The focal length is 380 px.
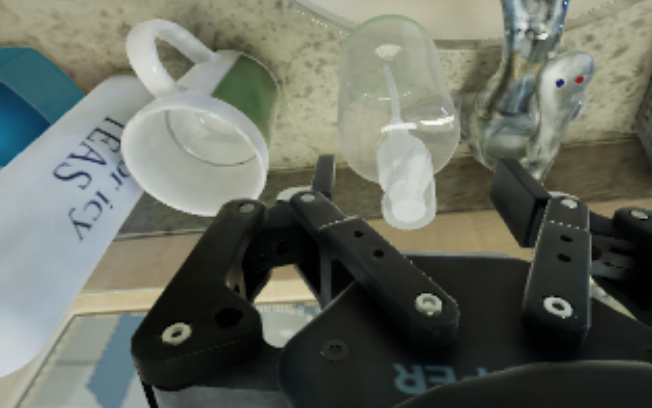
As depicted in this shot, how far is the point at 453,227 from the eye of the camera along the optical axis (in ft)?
0.962

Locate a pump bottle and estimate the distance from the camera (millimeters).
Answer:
(396,144), 192 millimeters

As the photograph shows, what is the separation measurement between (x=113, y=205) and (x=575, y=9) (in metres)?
0.377

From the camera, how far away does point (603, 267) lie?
0.117 meters

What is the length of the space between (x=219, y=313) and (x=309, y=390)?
0.98 inches

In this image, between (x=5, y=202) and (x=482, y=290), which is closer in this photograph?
(x=482, y=290)

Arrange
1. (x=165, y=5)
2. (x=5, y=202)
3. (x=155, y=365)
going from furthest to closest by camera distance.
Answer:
1. (x=165, y=5)
2. (x=5, y=202)
3. (x=155, y=365)

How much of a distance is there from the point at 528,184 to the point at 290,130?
0.826 ft

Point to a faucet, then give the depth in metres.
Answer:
(544, 136), 0.205 metres

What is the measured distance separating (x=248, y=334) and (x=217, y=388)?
0.037 ft

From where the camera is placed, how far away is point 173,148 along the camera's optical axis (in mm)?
294

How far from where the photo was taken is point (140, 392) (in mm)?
266

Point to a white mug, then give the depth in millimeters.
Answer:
[186, 165], 298 millimeters

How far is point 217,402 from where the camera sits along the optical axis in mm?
79

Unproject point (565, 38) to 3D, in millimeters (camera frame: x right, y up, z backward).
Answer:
(189, 130, -273)

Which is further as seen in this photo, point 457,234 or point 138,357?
point 457,234

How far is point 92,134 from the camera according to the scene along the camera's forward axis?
0.255 m

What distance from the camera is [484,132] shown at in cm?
27.5

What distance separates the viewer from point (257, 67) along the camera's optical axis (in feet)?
0.961

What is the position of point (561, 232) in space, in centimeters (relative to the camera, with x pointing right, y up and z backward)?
(6.3, -0.7, -9.6)
